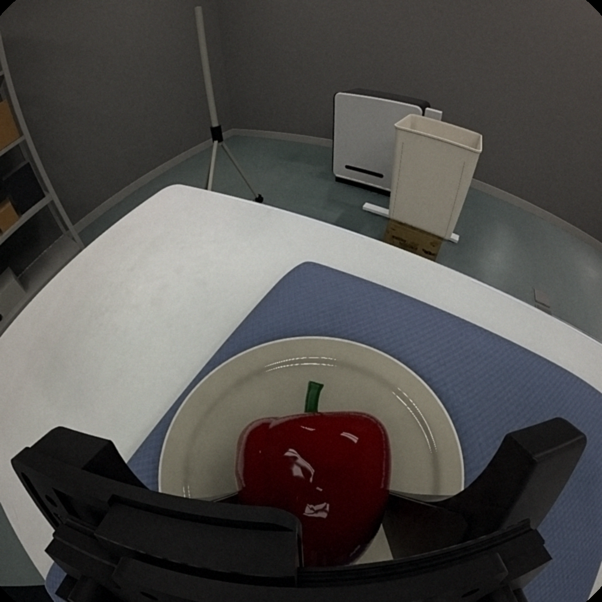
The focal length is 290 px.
1. how much to move the arm left or right and up or down so it lines up with the surface at (320, 359)
Roughly is fine.
You'd go 0 inches right and 2 inches up.
2. Does the ray from the fingers go within 2 inches of the surface at (411, 358)? Write 1 for yes and 0 for no.
0
3. In the wrist camera image, what side-to-side and up-down translation aligns the tool tip with the surface at (56, 337)? Roughly is fine.
Shift it 13 inches left and 1 inch up.
